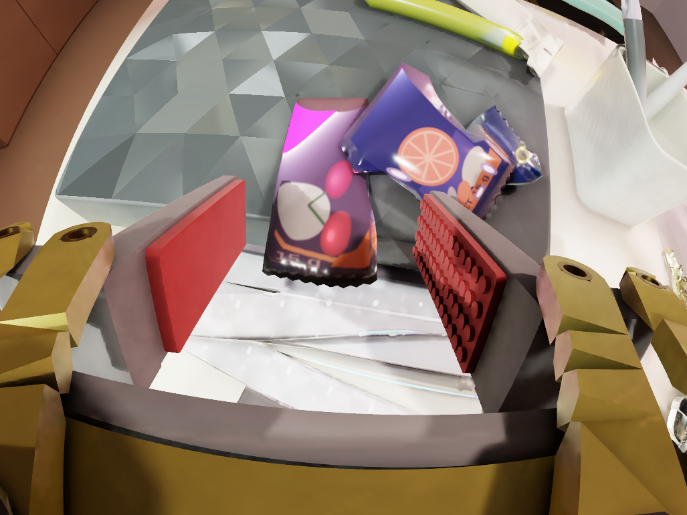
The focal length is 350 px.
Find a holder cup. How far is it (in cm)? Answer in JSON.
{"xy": [606, 162], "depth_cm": 15.7}
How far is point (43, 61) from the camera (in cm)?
102.9
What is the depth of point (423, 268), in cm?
9.6
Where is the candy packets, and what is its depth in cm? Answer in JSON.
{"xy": [437, 156], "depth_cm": 13.0}
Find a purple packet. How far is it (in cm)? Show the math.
Position in the image: (335, 206)
Edge pixels: (274, 192), (367, 192)
Size in pixels = 367 - 274 = 93 px
True size ≈ 3.7 cm
Distance from the camera = focal length * true size / size in pixels = 350 * 3.7 / 93 = 13.9 cm
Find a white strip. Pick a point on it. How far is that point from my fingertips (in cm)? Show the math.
Where the fingertips would meet: at (331, 216), depth ≈ 10.7 cm
White strip: at (299, 311), depth ≈ 16.6 cm
Ahead = object depth - fingertip depth = 16.6 - 10.7 = 5.9 cm
Right of the fingertips ≈ -1.6 cm
Down from the fingertips ≈ 3.5 cm
Distance = sqrt(ahead^2 + right^2 + down^2) = sqrt(5.9^2 + (-1.6)^2 + 3.5^2) = 7.0 cm
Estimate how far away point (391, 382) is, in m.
0.168
